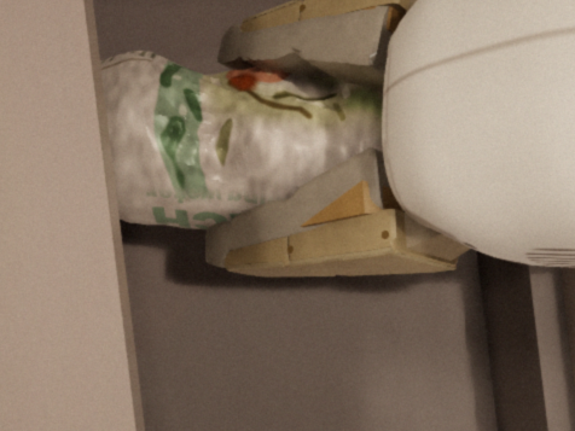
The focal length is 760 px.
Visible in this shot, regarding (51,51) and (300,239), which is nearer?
(51,51)

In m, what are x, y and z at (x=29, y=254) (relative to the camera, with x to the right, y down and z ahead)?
(-0.054, 0.008, 0.163)

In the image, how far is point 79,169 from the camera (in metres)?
0.16

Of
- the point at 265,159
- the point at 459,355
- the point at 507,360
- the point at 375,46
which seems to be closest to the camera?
the point at 375,46

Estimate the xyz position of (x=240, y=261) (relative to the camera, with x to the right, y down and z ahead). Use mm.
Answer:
(-16, 16, 261)

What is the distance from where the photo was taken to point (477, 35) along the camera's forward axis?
0.595 feet

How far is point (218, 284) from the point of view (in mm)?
368

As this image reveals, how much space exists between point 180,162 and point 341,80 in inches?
2.48

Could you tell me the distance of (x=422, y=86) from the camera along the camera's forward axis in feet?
0.63

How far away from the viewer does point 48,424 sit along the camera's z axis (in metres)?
0.16

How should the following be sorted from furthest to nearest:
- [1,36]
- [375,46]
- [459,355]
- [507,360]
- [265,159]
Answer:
[459,355]
[507,360]
[265,159]
[375,46]
[1,36]

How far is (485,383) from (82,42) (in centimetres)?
28.5

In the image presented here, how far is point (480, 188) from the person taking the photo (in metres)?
0.18

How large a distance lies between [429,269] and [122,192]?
10.7 cm

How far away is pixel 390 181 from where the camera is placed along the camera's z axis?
211 millimetres

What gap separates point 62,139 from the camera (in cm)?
16.4

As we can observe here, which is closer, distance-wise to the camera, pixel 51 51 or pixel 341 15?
pixel 51 51

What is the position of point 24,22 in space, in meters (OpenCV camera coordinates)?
(-0.055, -0.041, 0.164)

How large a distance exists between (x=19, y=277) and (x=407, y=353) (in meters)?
0.25

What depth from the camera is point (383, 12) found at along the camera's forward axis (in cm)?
23.2

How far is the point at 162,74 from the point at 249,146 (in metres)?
0.04

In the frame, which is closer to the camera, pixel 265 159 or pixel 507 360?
pixel 265 159
